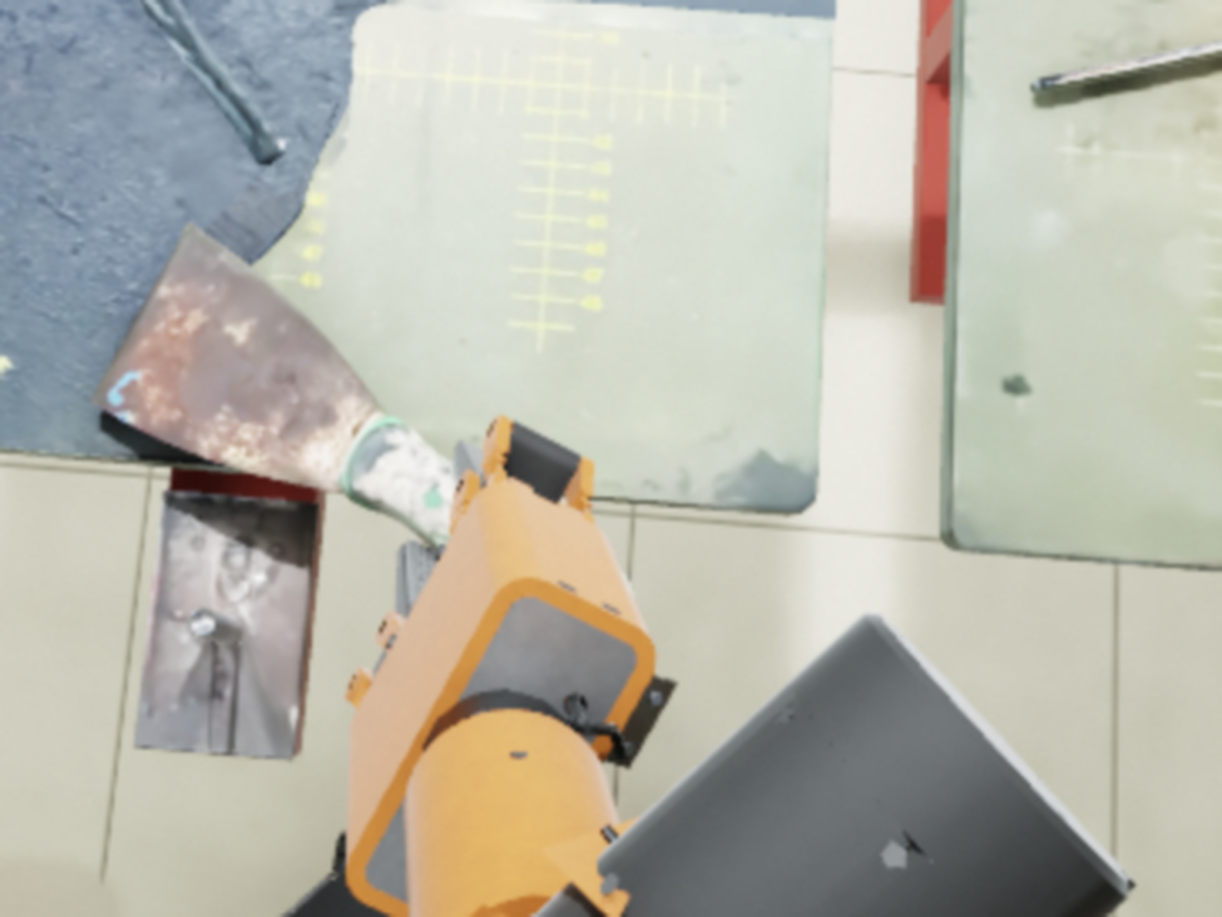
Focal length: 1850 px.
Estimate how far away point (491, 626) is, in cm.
40.4
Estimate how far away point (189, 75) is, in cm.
67.5
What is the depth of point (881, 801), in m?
0.249
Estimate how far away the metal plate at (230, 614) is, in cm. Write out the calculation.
Actual size: about 6.3 cm
Edges: (151, 607), (315, 623)
Apparent size = sqrt((315 - 151)^2 + (623 - 607)^2) = 165 px
Depth = focal length * actual size / apparent size = 1850 * 6.3 / 165 = 70.6 cm
